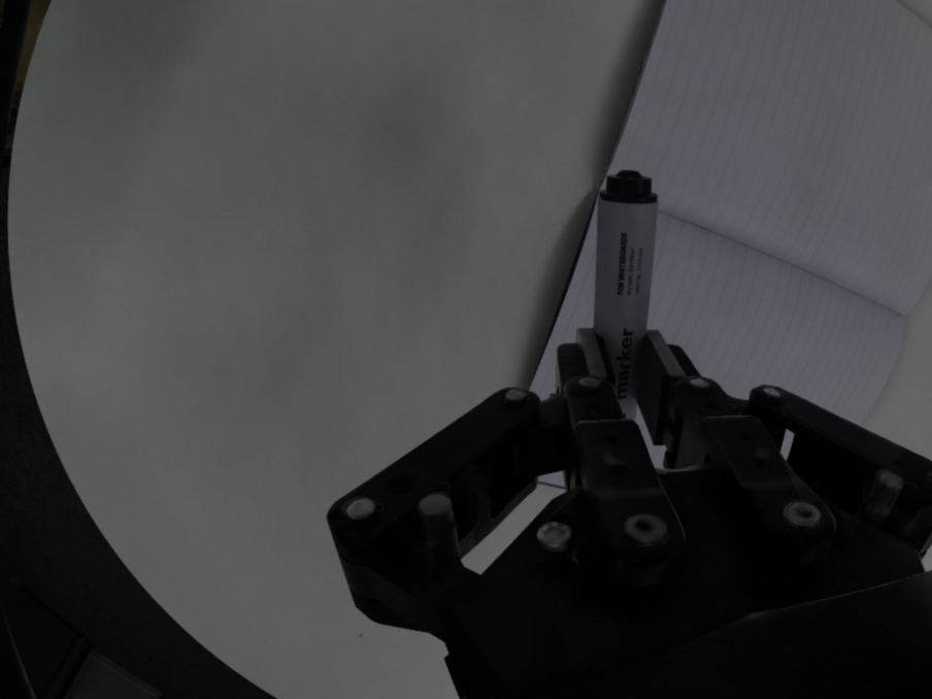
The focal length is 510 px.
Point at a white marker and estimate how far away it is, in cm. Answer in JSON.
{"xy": [630, 218], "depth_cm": 13.9}
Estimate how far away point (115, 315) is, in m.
0.259
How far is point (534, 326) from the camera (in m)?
0.271
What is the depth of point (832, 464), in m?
0.099
